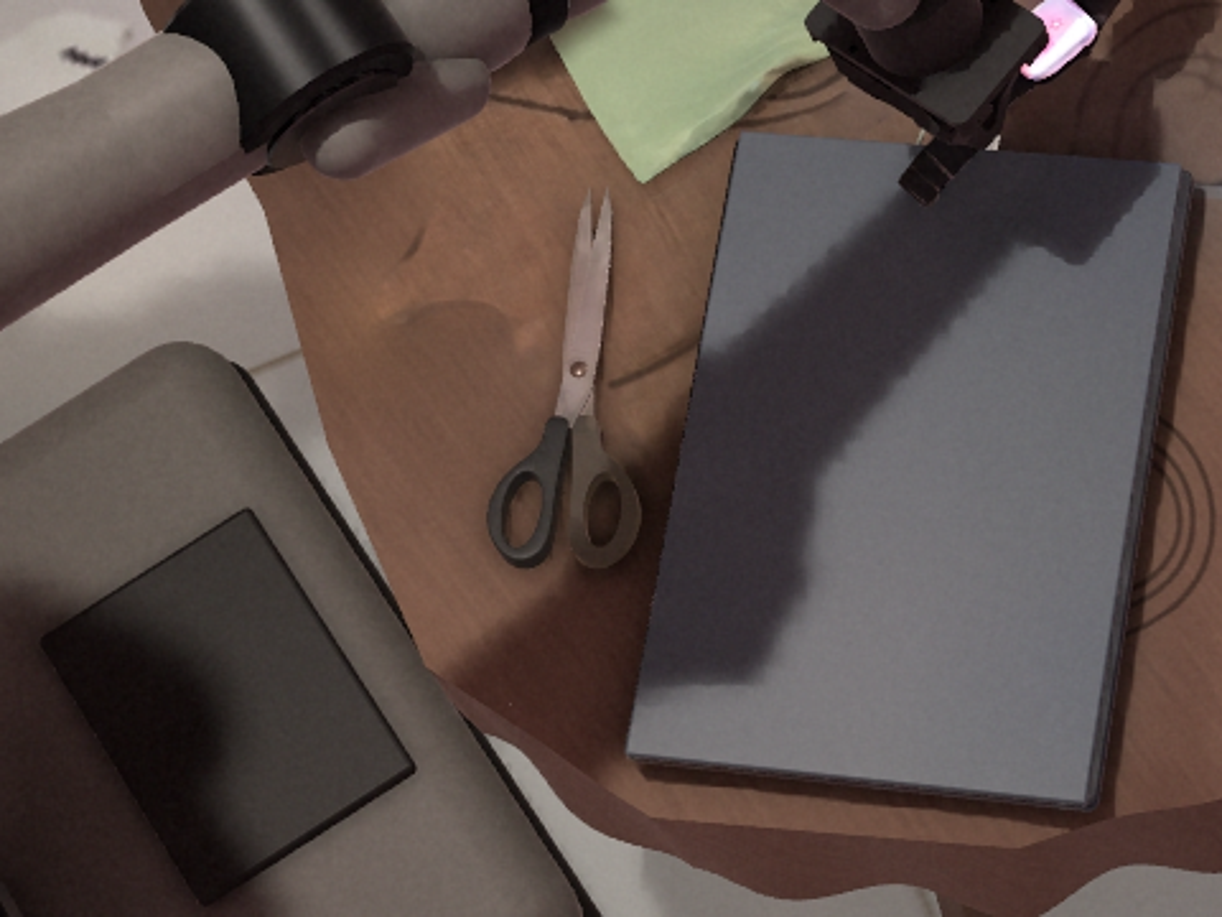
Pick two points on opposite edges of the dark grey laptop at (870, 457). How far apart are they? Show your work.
True span ≈ 22.9 cm
Edges: (685, 429), (1145, 499)
Span in the image = √((1145 - 685)² + (499 - 429)²) = 465 px
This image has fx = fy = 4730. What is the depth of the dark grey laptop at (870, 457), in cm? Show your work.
Distance from the camera = focal length × true span / span in the image = 4730 × 22.9 / 465 = 232.9 cm
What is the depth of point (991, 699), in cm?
222.1
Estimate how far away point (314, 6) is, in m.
1.876
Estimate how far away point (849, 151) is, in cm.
233.3
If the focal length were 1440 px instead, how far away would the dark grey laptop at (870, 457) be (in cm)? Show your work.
Distance from the camera = focal length × true span / span in the image = 1440 × 22.9 / 465 = 70.9 cm
